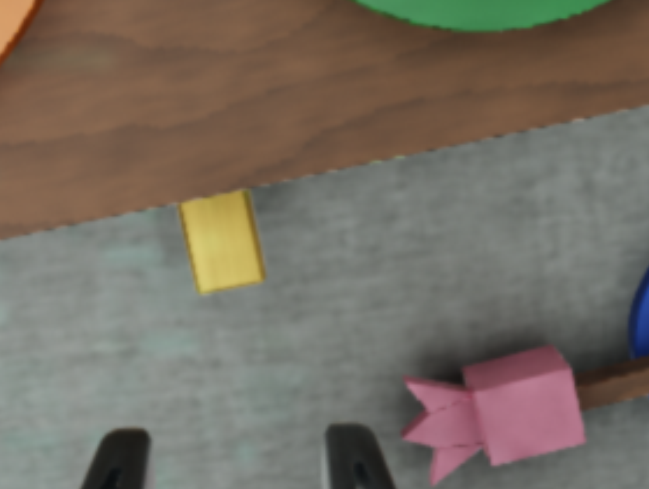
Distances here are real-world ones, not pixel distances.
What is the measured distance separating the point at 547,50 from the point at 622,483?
116 millimetres

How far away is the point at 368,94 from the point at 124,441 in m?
0.047

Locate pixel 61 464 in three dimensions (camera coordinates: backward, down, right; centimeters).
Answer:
(-17.8, 4.2, -5.0)

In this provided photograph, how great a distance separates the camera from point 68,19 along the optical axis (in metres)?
0.097

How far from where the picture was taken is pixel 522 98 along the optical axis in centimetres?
10.2

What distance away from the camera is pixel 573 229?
173 mm

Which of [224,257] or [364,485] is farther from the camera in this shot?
[224,257]

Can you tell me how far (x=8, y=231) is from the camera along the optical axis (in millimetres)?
101

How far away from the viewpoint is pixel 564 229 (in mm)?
173

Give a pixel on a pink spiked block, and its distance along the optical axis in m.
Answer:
(540, 422), 0.169 m

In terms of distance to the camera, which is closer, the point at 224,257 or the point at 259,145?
the point at 259,145

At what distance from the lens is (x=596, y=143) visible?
6.67 inches

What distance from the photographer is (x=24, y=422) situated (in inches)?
6.87

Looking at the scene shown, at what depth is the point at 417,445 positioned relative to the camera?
0.183m

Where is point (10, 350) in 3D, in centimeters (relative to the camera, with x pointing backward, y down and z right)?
(-17.0, 1.9, -5.8)

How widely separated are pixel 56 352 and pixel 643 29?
4.55 inches

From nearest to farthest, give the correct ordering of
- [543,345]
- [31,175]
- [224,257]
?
[31,175], [224,257], [543,345]
